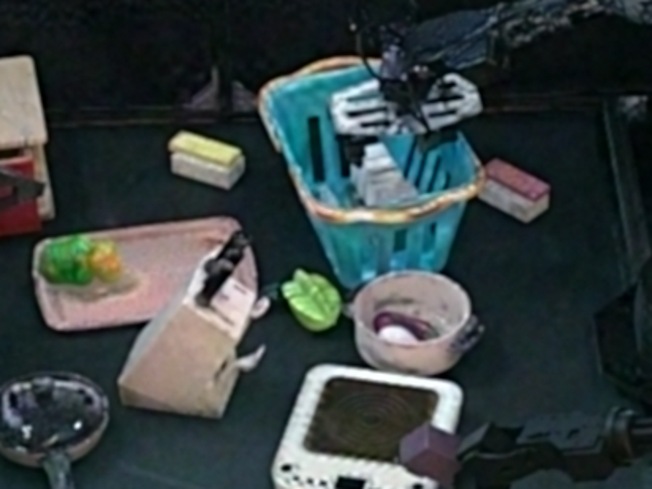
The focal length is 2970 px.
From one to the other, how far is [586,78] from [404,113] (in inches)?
15.49

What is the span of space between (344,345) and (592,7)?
18.24 inches

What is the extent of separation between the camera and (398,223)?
2964 millimetres

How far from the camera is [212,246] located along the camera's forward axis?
3.094m

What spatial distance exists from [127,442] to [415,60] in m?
0.460

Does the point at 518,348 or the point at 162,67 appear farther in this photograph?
the point at 162,67

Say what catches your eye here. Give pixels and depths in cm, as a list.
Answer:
- white toy induction cooker (344,440): 280.3 cm
- pot (431,299): 299.0 cm
- lidded pan (53,396): 283.8 cm
- knife block (182,331): 282.8 cm
- green toy produce (303,296): 298.3 cm

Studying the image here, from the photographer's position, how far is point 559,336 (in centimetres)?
297.1

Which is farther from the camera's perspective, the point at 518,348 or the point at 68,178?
the point at 68,178

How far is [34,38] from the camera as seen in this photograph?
3.221 meters

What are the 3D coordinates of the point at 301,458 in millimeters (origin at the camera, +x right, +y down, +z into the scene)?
(-23, 201, 2788)

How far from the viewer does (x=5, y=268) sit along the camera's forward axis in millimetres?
3078

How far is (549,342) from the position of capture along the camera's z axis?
296.4 centimetres

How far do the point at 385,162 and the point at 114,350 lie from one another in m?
0.348

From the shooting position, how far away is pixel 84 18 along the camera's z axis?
3.206m

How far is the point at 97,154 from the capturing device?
323.2cm

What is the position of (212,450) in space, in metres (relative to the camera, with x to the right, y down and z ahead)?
(-0.109, 0.198, 2.850)
